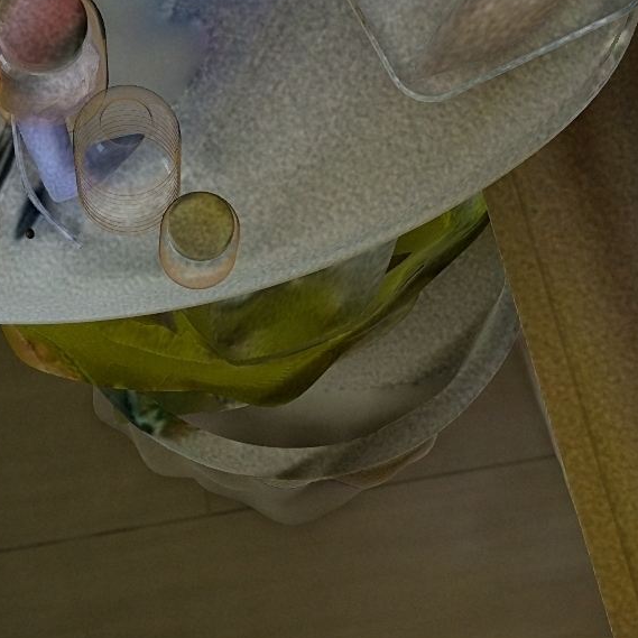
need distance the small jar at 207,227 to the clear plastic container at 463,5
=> 0.18 metres.
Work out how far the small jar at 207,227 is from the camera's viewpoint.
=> 2.01 metres.
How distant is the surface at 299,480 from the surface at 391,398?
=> 0.09 metres.
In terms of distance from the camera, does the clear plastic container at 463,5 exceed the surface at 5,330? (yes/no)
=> No.
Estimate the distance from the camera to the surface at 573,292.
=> 2.35 metres.
